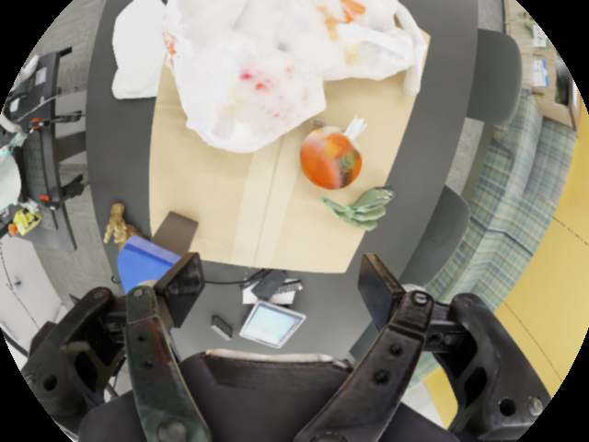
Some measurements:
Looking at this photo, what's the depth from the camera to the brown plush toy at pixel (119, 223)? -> 478 millimetres
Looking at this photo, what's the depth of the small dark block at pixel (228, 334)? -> 797 millimetres
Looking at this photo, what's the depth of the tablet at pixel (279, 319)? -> 753 millimetres
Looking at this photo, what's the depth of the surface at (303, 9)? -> 133 millimetres
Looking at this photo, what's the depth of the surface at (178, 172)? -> 260 millimetres
